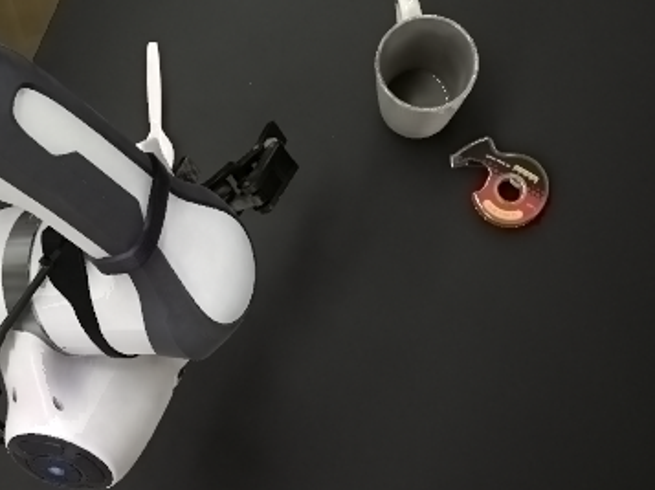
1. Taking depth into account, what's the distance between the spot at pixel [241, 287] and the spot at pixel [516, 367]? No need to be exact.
About 46 cm
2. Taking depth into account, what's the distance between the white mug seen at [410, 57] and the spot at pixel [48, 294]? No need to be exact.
About 51 cm
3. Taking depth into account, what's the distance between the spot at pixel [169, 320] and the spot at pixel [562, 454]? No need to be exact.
About 53 cm
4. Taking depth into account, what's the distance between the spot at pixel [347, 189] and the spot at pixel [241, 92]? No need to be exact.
About 14 cm
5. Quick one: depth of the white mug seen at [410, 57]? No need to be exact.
About 105 cm
